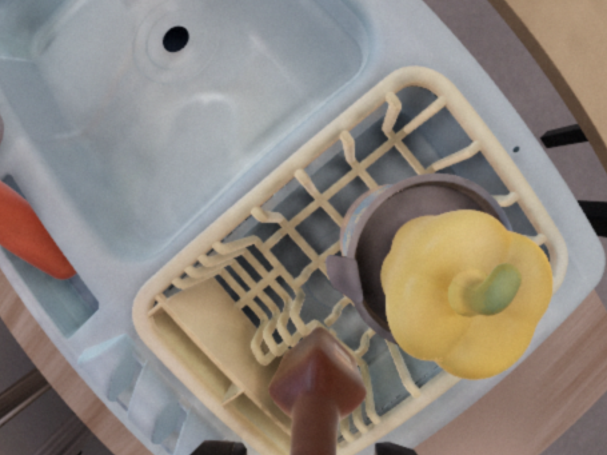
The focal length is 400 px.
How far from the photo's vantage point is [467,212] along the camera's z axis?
0.101 meters

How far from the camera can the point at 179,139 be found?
23.2cm

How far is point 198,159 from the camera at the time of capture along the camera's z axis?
0.763 feet

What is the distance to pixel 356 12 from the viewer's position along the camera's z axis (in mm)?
173

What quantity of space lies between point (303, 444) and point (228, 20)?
0.754 feet

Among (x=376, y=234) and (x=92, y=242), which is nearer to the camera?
(x=376, y=234)

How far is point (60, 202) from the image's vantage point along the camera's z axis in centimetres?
18.3

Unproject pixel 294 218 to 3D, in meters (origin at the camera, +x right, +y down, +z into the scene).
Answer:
(-0.005, -0.005, 0.223)

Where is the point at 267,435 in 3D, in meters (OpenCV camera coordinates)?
(-0.019, 0.108, 0.190)

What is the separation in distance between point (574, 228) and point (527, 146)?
0.165ft

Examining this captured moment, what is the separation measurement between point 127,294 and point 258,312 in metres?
0.070

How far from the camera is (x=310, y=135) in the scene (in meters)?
0.174

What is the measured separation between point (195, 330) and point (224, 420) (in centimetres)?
4.8

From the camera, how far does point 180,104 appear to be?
0.754 feet

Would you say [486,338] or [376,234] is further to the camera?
[376,234]

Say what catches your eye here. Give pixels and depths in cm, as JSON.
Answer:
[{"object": "yellow dish rack", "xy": [176, 326], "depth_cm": 19.9}, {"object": "reddish-brown bottle", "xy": [316, 402], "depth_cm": 14.8}, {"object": "yellow bell pepper", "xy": [482, 270], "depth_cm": 9.6}]

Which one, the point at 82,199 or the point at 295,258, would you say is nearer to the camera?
the point at 82,199

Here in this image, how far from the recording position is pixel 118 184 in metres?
0.227
